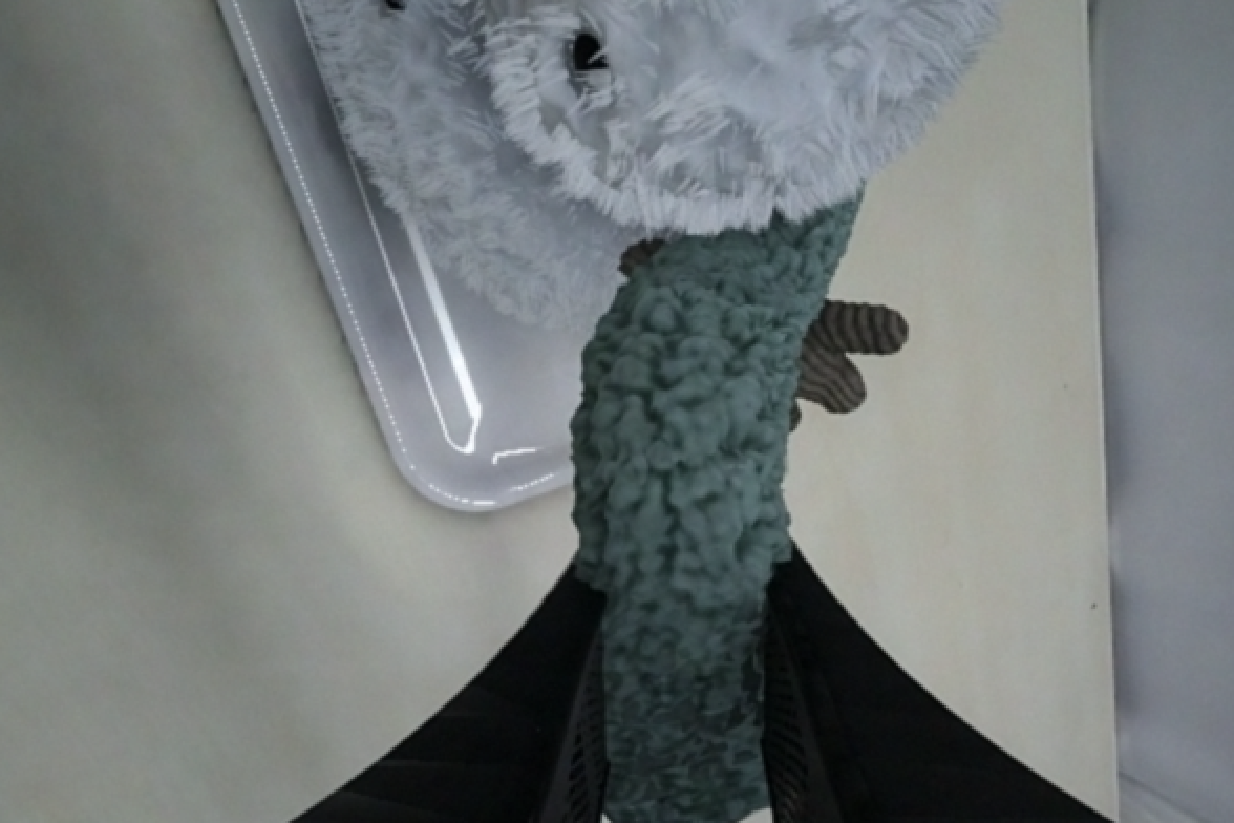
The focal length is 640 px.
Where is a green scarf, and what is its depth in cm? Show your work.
Location: (668, 364)
Edge pixels: (571, 487), (791, 521)
Apparent span = √((791 − 571)² + (521 − 487)²) = 223 px
Actual span ≈ 3.1 cm
Distance from the camera = focal length × actual span / apparent span = 640 × 3.1 / 223 = 8.9 cm
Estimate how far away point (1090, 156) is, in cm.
39.7
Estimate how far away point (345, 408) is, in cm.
23.0
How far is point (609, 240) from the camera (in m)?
0.167
